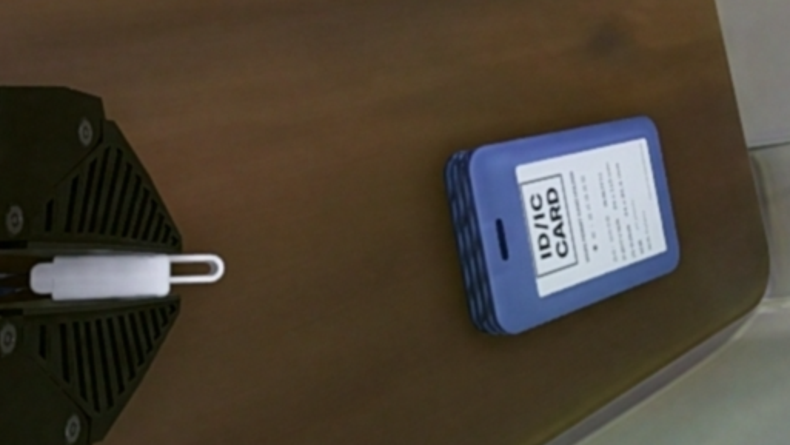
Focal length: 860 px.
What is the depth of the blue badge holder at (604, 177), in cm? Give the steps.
True size ~ 6.8 cm
Edges: (557, 132), (589, 303)
Size in pixels = sqrt((589 - 557)**2 + (303 - 132)**2) = 174 px
Distance = focal length * true size / size in pixels = 860 * 6.8 / 174 = 33.6 cm
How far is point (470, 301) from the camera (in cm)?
30.9
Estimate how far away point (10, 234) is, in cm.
13.4
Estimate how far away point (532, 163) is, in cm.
32.1
